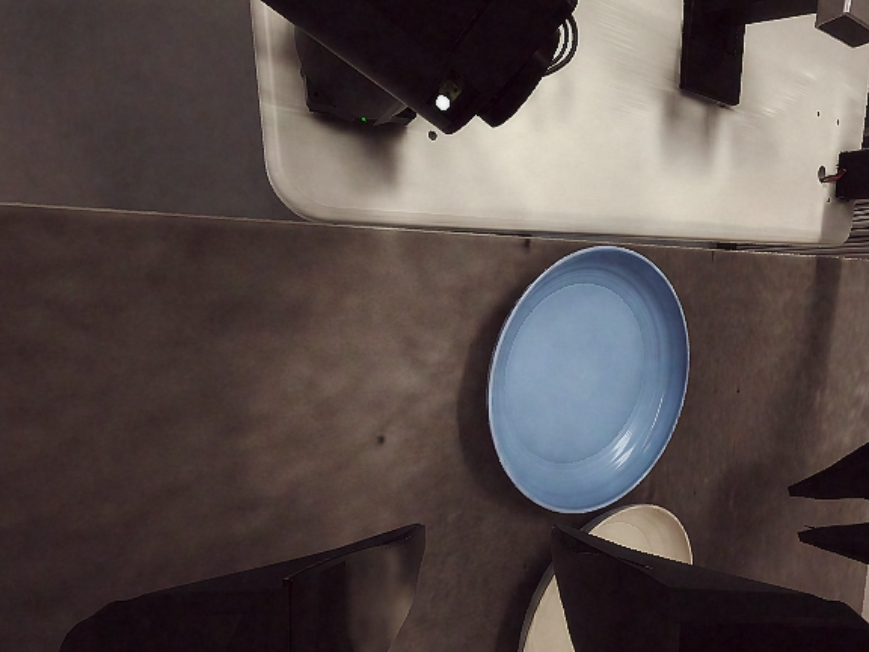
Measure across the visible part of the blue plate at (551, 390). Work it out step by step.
Real size: about 19.9 cm
Opposite edges: (544, 508), (630, 250)
Size in pixels = sqrt((630 - 544)^2 + (508 - 250)^2) = 272 px
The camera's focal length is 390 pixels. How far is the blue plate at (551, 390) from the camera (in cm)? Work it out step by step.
Depth = focal length * real size / size in pixels = 390 * 19.9 / 272 = 28.5 cm
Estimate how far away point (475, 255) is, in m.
0.259
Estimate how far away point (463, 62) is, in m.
0.102
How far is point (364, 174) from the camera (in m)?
0.214
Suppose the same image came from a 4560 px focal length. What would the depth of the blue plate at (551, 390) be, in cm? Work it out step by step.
Depth = focal length * real size / size in pixels = 4560 * 19.9 / 272 = 333.6 cm
